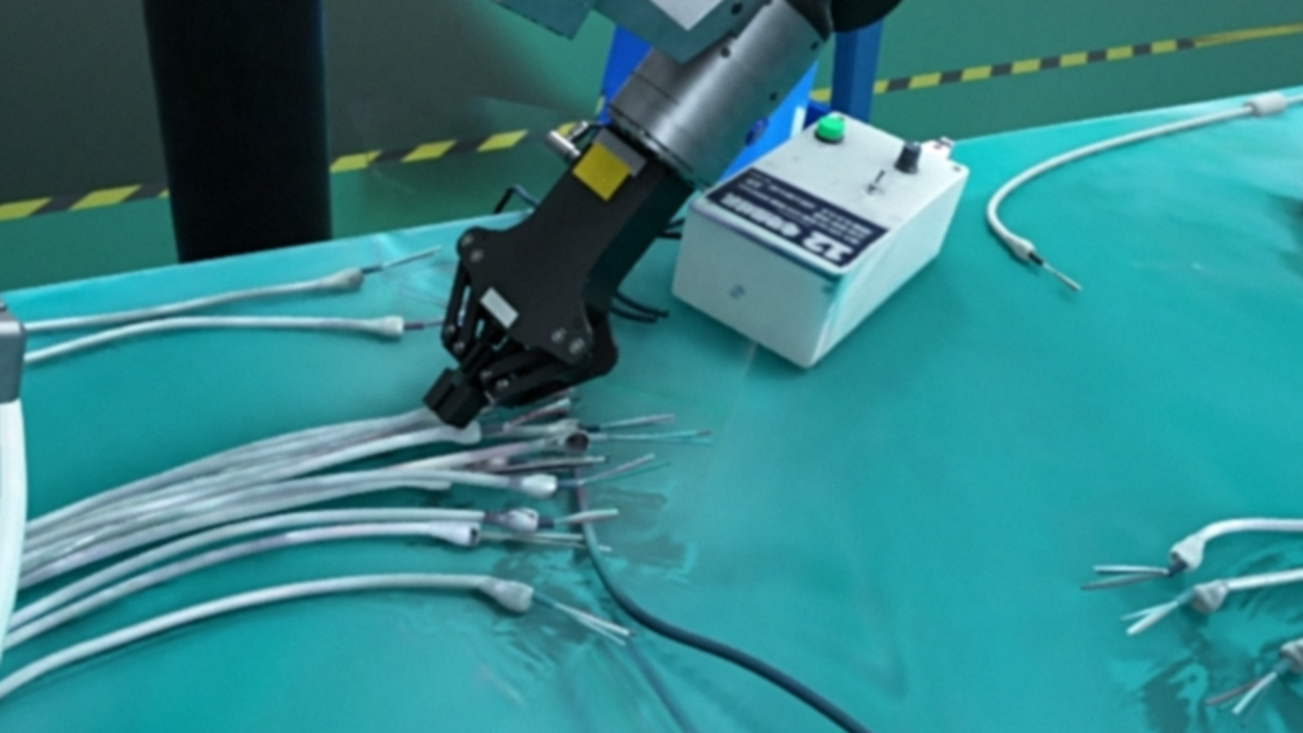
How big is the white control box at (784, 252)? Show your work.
Physical size ≈ 15.2 cm
Opposite edges: (713, 316), (911, 141)
Size in the image = √((911 − 713)² + (316 − 141)²) = 264 px
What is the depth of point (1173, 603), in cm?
47.9
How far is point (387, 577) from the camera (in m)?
0.470
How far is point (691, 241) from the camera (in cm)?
61.3
